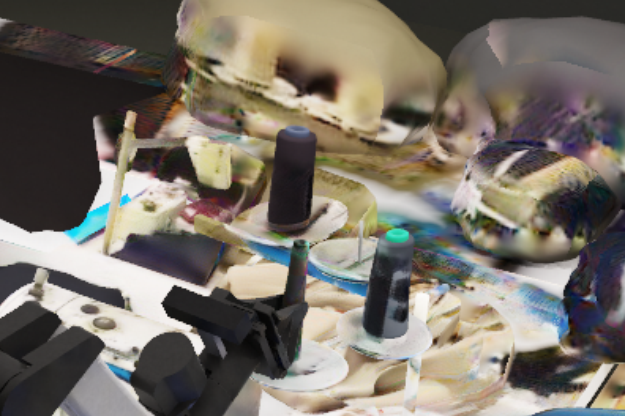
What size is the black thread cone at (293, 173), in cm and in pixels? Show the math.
Physical span ≈ 13.5 cm
Edge pixels: (287, 231), (299, 126)
Span in the image = √((299 − 287)² + (231 − 126)²) = 106 px
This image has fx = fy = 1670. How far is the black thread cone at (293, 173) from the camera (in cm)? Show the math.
Distance from the camera = focal length × physical span ÷ span in the image = 1670 × 13.5 ÷ 106 = 212.7 cm
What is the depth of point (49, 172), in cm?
276.8
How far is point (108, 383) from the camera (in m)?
1.569
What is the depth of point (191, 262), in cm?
253.7
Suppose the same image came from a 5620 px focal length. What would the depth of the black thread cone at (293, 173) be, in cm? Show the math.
Distance from the camera = focal length × physical span ÷ span in the image = 5620 × 13.5 ÷ 106 = 715.8 cm
